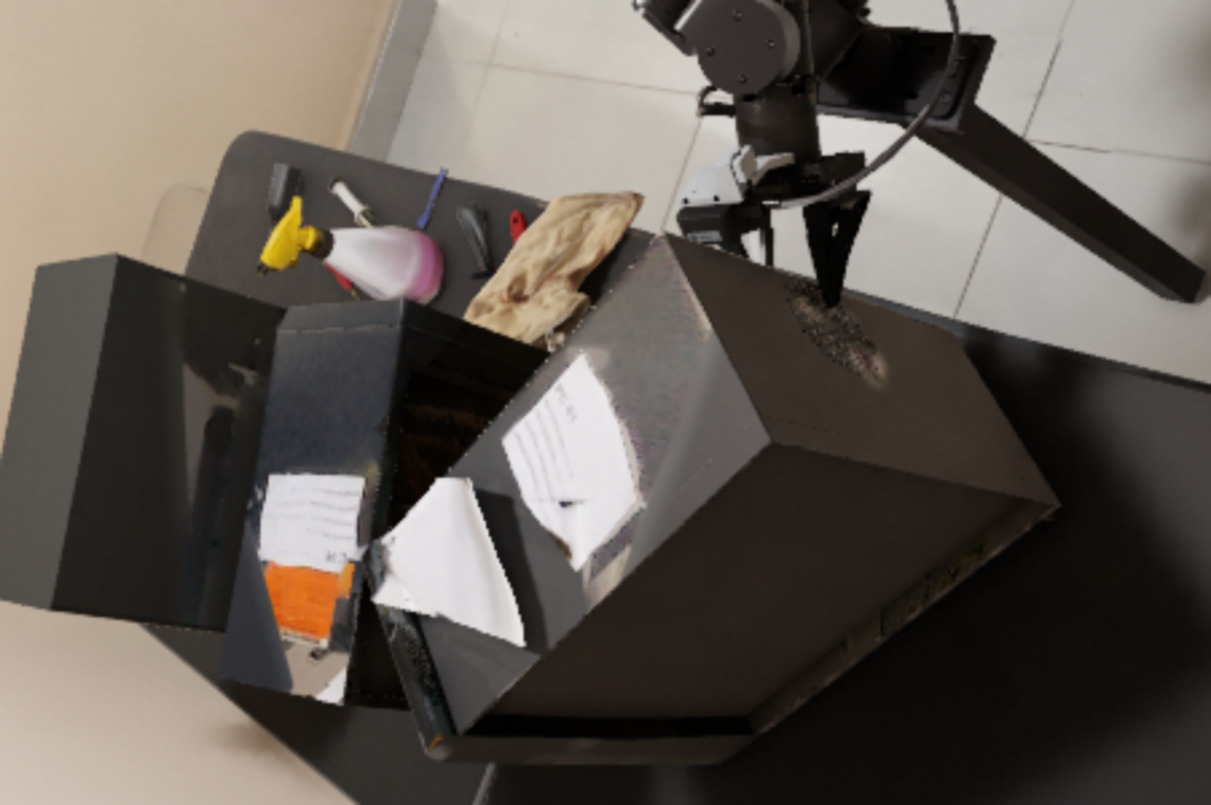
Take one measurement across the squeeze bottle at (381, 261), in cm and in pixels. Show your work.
True size ≈ 14.0 cm
Endpoints: (325, 258), (445, 266)
Size in the image = √((445 − 325)² + (266 − 258)²) = 120 px
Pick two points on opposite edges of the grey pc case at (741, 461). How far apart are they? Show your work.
True size ≈ 49.1 cm
Endpoints: (411, 707), (928, 322)
Size in the image = √((928 − 411)² + (707 − 322)²) = 645 px
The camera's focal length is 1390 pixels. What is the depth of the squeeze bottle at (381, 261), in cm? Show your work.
Distance = focal length × true size / size in the image = 1390 × 14.0 / 120 = 162.2 cm
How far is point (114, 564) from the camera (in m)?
1.35
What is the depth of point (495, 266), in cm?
155.0
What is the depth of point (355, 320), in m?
1.14
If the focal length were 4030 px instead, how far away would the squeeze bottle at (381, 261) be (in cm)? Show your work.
Distance = focal length × true size / size in the image = 4030 × 14.0 / 120 = 470.2 cm
